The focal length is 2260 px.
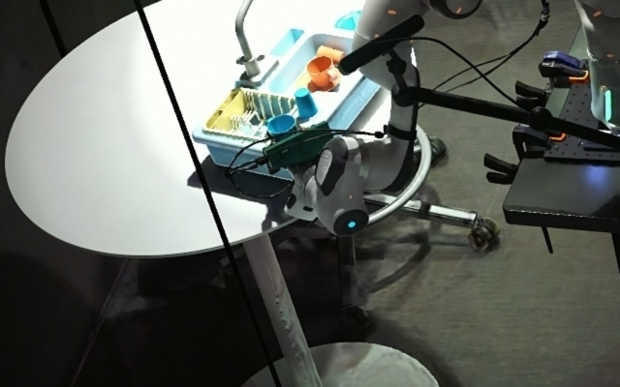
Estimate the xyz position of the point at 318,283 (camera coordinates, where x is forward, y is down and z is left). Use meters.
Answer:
(5.904, 0.237, -0.022)

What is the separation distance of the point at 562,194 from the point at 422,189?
1710 millimetres

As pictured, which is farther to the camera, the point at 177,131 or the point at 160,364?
the point at 160,364

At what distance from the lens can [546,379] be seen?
5435 millimetres

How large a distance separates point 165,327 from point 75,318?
0.787 feet

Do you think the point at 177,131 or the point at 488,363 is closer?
the point at 177,131

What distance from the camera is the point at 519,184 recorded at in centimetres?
444.0

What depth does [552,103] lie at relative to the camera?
15.098ft

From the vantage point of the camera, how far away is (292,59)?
4718 millimetres

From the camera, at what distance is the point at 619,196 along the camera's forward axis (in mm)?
4345

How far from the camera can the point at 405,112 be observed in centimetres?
421.6

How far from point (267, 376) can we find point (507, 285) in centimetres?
64.9

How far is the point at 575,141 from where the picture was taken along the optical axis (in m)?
4.47

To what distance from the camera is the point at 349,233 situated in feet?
13.91

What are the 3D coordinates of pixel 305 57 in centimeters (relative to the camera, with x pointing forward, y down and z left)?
(475.5, -28.7, 0.9)

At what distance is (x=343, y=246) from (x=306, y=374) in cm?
55.0
